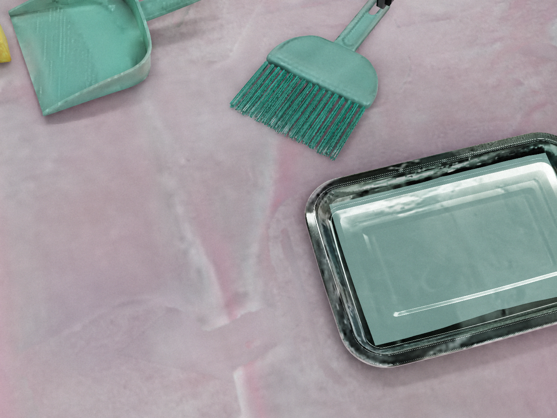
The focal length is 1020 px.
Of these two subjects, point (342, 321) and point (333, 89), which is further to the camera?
point (333, 89)

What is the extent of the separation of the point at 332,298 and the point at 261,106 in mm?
225

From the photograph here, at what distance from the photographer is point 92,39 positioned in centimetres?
104.8

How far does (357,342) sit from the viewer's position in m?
0.85

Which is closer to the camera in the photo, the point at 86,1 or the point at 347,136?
the point at 347,136

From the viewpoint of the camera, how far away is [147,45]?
1022mm

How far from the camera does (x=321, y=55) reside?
1.02 meters

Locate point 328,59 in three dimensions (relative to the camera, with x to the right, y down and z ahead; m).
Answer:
(0.050, -0.149, 1.021)

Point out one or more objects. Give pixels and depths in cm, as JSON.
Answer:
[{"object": "green brush", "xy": [304, 53], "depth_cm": 102.7}, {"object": "pale green rectangle", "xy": [460, 241], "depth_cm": 91.3}]

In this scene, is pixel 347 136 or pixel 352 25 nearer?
pixel 347 136

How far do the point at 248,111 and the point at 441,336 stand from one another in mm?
294

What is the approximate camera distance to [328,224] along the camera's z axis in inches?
36.70

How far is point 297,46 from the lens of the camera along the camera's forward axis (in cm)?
103.2

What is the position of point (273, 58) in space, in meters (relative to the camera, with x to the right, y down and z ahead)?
(-0.005, -0.151, 1.026)

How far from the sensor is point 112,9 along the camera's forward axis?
3.504 ft

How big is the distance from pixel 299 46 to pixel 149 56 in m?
0.15

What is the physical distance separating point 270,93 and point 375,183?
5.87 inches

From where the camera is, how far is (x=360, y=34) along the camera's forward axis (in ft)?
3.41
